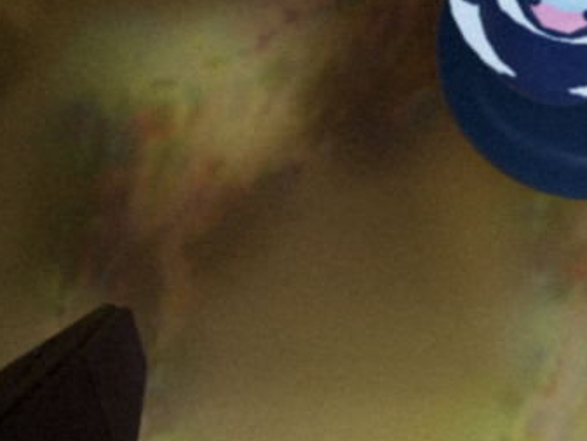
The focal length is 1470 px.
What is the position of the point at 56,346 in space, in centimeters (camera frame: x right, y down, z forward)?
(-2.1, 1.1, 13.2)

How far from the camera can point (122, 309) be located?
14.7 cm

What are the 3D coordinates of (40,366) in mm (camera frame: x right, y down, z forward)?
(-21, 12, 125)

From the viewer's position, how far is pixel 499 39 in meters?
0.193

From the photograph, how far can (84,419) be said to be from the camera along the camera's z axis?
0.131 m

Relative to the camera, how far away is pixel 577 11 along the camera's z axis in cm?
17.8

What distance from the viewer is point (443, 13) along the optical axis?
21.2cm

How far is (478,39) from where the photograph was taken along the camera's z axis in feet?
0.644

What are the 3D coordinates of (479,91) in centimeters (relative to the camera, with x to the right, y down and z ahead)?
(2.7, -1.8, 20.8)

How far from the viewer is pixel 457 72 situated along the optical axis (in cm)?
21.0

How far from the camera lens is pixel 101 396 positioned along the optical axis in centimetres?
13.6

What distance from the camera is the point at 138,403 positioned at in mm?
153
